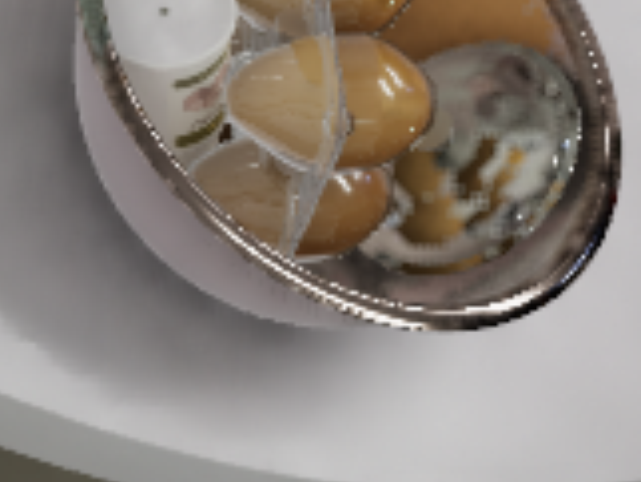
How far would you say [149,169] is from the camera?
5.371ft

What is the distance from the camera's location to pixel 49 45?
1724 mm

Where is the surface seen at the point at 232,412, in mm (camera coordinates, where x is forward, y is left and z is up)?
(1687, 28, -54)

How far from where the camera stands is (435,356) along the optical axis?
174.5cm

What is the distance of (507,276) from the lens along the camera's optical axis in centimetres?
169.7

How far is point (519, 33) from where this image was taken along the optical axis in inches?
69.02

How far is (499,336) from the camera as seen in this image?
176.5 centimetres

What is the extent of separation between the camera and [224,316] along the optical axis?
1705 millimetres

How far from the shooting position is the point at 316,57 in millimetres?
1643

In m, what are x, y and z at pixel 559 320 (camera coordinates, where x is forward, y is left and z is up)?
(1.784, -0.080, -0.027)

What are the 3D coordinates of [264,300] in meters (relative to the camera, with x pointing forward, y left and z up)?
(1.660, 0.017, -0.018)

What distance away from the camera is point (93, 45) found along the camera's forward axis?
1625 mm
